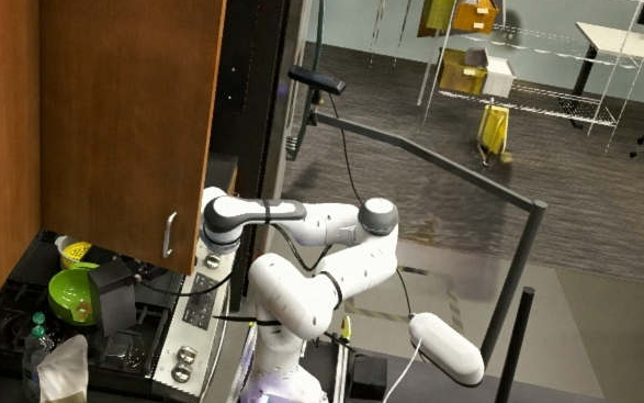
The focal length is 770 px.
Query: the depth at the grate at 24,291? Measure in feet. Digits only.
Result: 7.1
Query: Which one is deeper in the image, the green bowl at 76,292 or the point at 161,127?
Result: green bowl at 76,292
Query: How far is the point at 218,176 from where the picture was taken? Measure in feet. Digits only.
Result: 10.2
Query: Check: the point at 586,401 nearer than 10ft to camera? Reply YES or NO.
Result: YES
